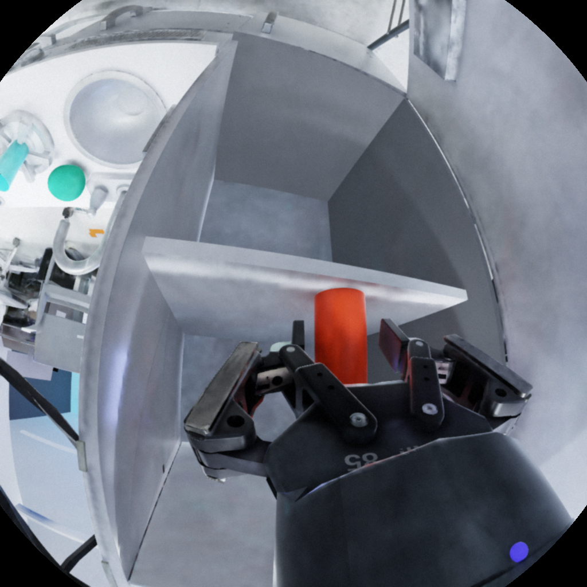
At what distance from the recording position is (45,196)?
28.3cm

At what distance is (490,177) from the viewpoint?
0.135 meters

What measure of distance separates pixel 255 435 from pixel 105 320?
0.067m

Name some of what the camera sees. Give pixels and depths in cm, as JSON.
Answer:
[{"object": "green ball-like toy", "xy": [69, 182], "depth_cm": 22.8}, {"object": "gray sink bowl", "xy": [96, 129], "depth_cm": 22.7}, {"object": "faucet handle", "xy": [99, 191], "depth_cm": 28.2}]

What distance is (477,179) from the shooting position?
0.508 feet

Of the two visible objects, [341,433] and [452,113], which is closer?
[341,433]

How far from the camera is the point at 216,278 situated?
141 millimetres

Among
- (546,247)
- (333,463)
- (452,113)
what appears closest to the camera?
(333,463)

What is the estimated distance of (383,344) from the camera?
15.9cm

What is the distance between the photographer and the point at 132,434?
0.095m

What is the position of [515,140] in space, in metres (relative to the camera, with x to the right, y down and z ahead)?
(0.143, -0.098, 0.093)

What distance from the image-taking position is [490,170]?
132 millimetres

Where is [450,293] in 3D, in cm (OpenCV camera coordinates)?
(12.5, 0.0, 17.1)

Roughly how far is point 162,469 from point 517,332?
294mm

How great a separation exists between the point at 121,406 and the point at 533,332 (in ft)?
0.767

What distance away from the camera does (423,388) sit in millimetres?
80

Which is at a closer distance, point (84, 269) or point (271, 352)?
point (271, 352)

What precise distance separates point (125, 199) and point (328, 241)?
406 mm
